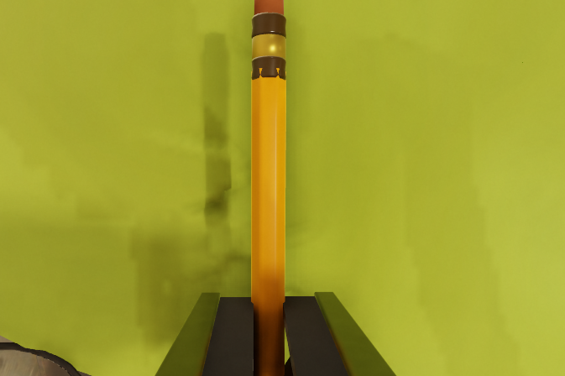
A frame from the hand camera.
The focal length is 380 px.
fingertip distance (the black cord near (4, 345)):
7.9 cm
